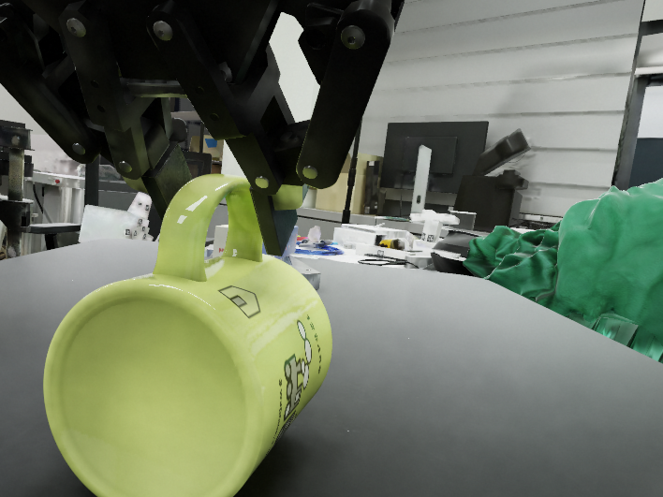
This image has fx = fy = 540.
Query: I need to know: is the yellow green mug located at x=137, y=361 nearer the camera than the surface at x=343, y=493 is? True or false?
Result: true
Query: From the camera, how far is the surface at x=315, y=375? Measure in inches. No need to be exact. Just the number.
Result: 9
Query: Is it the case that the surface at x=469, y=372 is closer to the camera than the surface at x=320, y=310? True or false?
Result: false
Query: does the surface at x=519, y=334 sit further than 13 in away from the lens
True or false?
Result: true
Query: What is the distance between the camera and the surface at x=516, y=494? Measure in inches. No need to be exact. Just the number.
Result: 9
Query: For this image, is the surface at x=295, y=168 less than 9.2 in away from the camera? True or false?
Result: true
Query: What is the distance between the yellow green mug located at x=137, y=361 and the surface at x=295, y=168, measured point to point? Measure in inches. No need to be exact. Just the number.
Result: 3
